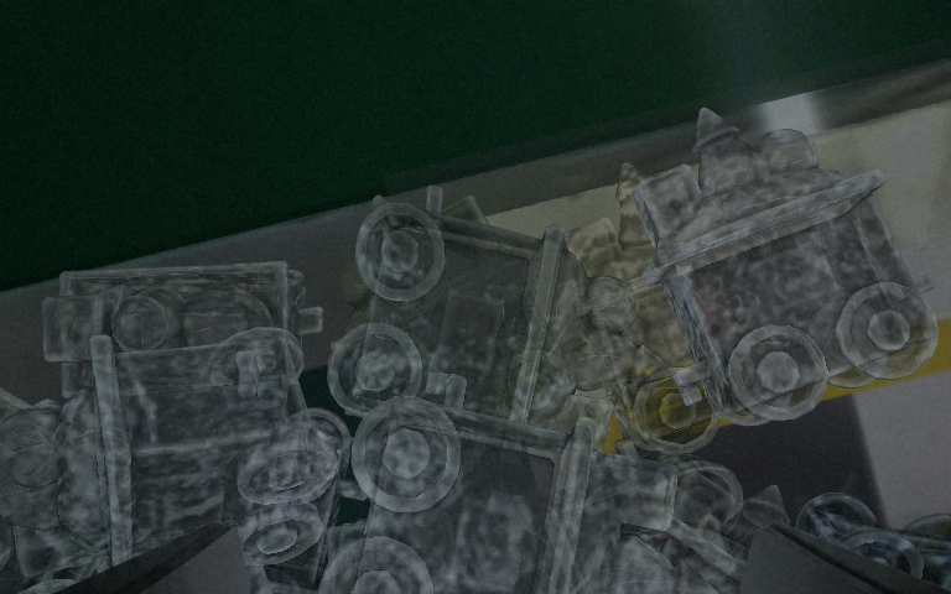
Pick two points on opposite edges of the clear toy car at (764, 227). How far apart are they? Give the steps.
Actual size ≈ 6.8 cm
Edge pixels: (723, 118), (825, 388)
Size in the image = √((825 - 723)² + (388 - 118)²) = 289 px
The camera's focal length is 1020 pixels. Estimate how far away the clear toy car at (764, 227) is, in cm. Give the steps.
Depth = focal length × actual size / size in the image = 1020 × 6.8 / 289 = 24.0 cm
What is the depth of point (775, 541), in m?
0.097
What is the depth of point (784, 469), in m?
0.285
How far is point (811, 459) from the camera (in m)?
0.285
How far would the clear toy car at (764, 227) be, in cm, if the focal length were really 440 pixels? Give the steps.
Depth = focal length × actual size / size in the image = 440 × 6.8 / 289 = 10.4 cm
